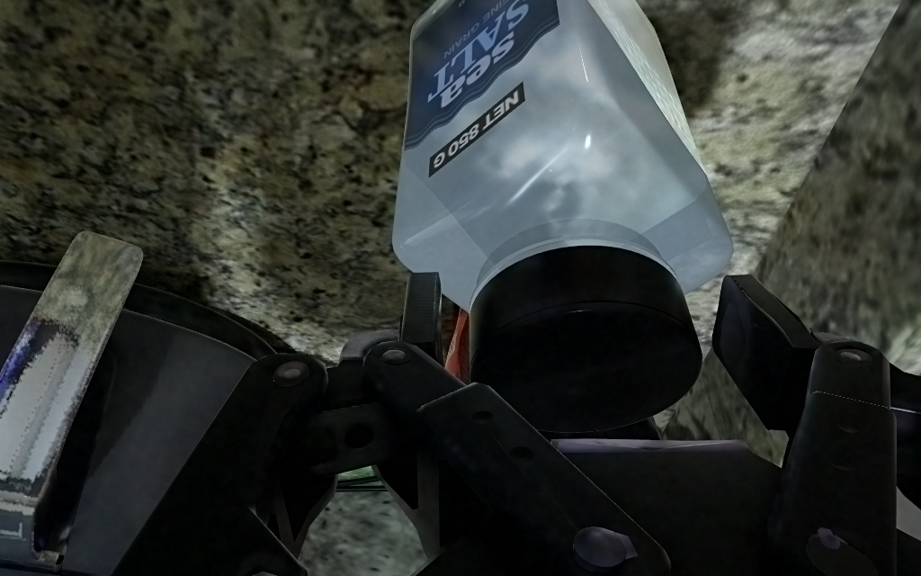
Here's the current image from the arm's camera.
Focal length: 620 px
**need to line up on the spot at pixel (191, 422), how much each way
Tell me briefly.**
That's 0.173 m to the left and 0.131 m down.

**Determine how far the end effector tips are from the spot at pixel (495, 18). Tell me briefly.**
It's 0.092 m.

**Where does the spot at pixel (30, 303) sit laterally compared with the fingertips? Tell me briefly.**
Just about 0.248 m to the left.

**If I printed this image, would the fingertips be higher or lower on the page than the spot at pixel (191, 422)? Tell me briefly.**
The fingertips are higher in the image.

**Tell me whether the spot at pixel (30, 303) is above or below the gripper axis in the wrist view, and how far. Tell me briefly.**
A correction of 0.068 m down.

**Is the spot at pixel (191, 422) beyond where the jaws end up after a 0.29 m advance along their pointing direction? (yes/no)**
No.

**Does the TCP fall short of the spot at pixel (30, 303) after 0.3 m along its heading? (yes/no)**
No.

